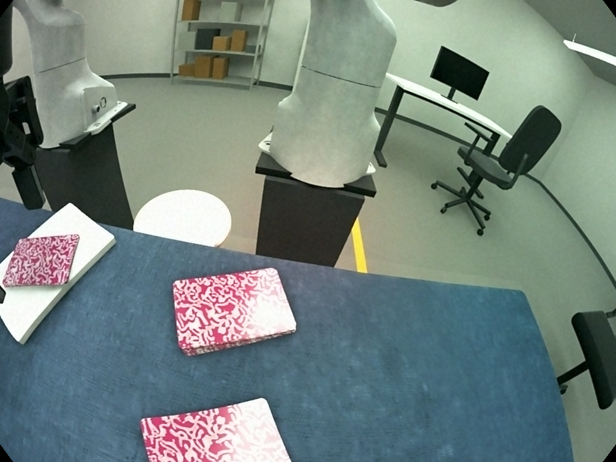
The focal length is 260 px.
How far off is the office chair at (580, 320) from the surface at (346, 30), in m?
1.281 m
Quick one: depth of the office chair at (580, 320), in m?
0.585 m
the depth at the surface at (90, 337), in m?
0.136 m
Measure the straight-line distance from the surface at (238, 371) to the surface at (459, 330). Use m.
0.213 m
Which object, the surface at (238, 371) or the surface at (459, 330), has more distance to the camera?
the surface at (459, 330)
